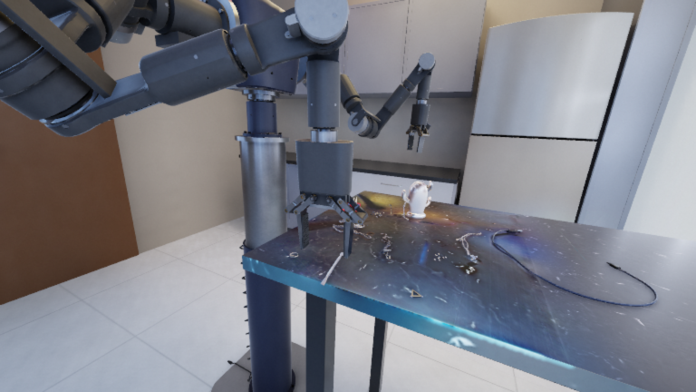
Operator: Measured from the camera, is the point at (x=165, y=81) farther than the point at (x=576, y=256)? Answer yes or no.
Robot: no
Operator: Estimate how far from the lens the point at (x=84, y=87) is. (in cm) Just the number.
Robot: 28.9
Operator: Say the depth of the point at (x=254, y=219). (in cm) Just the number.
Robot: 91.1
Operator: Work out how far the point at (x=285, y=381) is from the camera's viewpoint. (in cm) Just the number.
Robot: 113.7
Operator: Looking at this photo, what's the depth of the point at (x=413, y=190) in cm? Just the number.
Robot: 76.8
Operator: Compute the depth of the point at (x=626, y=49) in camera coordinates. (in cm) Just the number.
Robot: 135.0
